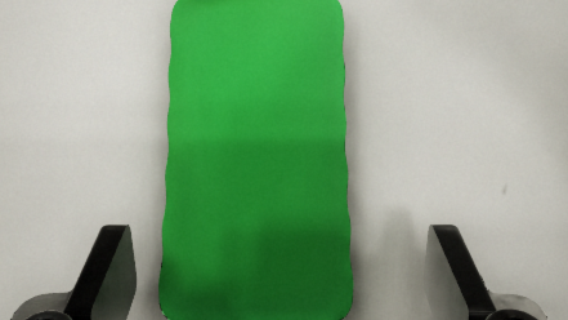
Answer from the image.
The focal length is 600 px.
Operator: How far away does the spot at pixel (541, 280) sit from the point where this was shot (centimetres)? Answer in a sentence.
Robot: Its depth is about 19.4 cm.
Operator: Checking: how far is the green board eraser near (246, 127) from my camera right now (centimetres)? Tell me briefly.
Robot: 18.5 cm from the camera.
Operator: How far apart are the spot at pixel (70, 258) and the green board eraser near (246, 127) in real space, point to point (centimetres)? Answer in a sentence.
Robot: I get 7.1 cm.
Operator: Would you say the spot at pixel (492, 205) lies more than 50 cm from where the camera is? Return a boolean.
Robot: False
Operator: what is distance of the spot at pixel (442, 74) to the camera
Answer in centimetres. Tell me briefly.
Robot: Roughly 21.0 cm from the viewpoint.
